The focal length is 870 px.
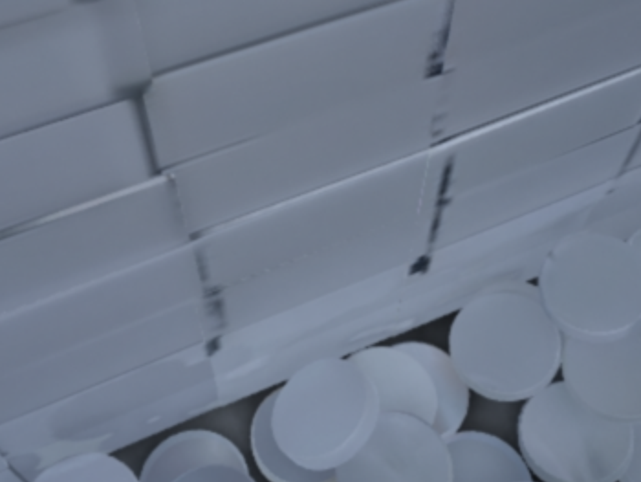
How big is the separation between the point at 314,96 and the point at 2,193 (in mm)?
94

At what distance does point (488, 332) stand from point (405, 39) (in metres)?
0.207

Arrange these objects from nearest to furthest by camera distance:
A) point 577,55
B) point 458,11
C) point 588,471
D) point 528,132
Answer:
point 458,11 < point 577,55 < point 528,132 < point 588,471

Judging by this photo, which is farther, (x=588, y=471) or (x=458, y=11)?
(x=588, y=471)

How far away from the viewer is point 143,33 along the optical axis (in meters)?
0.211

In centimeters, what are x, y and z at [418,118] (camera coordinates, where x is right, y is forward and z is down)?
(3.3, 29.7, -4.2)

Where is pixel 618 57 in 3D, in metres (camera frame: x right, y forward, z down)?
(0.108, 0.320, -0.067)

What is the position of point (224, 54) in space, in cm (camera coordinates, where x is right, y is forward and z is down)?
(-2.6, 22.9, -5.0)

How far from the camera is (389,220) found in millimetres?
348

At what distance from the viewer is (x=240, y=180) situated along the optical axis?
11.11 inches

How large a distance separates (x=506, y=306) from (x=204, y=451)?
0.534ft

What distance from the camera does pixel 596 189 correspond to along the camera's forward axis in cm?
41.1

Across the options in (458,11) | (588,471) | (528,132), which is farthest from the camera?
(588,471)

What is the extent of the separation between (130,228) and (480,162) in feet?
0.459

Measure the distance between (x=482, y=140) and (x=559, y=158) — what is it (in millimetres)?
58

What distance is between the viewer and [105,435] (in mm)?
408

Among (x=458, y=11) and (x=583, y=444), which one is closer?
(x=458, y=11)

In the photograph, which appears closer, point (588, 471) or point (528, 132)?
point (528, 132)

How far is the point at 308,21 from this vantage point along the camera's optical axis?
233 millimetres

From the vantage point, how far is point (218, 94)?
0.794 feet

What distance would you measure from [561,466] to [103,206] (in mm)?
261

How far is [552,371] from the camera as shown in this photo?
416 mm

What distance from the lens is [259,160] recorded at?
277 mm
